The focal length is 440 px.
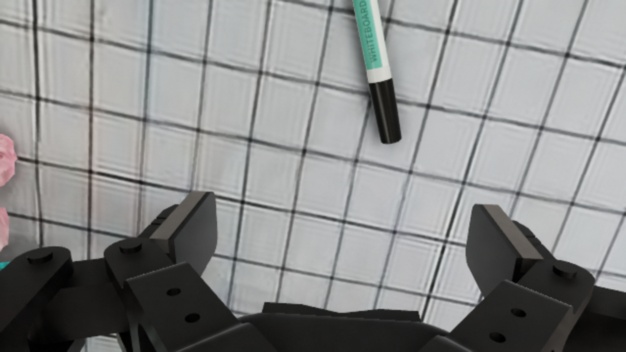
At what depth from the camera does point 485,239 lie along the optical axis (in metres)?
0.128

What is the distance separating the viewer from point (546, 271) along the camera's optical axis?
0.099 metres

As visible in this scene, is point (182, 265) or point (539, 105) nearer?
point (182, 265)

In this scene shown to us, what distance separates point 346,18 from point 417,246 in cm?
16.9

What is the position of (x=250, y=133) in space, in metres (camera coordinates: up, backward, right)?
(0.030, -0.303, -0.043)

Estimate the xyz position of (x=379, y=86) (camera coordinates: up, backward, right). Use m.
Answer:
(0.056, -0.272, 0.041)

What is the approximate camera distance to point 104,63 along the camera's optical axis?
0.964 feet

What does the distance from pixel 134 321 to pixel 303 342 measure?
3.3cm

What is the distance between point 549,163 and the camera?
298mm

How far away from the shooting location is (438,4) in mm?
270

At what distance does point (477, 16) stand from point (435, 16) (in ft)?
0.085

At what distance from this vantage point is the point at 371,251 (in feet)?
1.071

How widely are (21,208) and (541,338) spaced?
369 millimetres

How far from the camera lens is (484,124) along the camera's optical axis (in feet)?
0.958

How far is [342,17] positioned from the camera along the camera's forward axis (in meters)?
0.276

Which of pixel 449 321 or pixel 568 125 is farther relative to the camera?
pixel 449 321

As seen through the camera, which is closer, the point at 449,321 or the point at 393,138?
the point at 393,138
